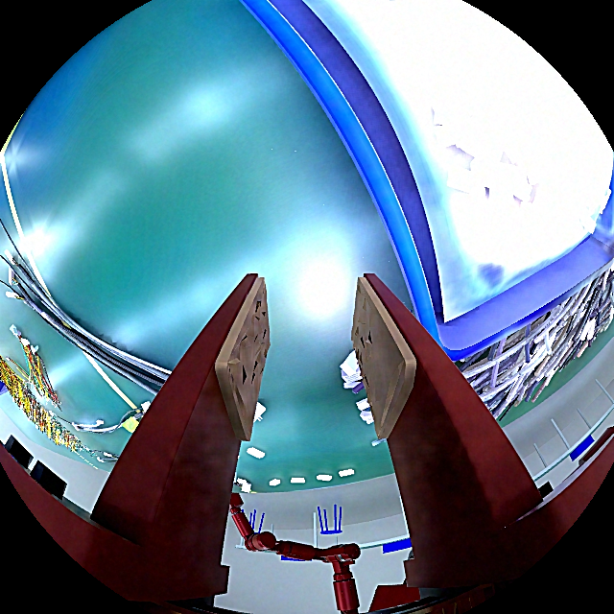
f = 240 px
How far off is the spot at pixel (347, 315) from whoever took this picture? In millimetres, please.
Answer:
About 160 millimetres
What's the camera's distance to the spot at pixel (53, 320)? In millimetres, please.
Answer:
About 151 millimetres
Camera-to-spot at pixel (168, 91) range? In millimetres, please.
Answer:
About 83 millimetres
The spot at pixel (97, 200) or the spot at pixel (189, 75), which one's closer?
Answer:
The spot at pixel (189, 75)
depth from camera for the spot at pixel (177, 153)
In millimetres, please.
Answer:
About 105 millimetres
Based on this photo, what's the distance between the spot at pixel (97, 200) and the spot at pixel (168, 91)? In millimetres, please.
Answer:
About 91 millimetres
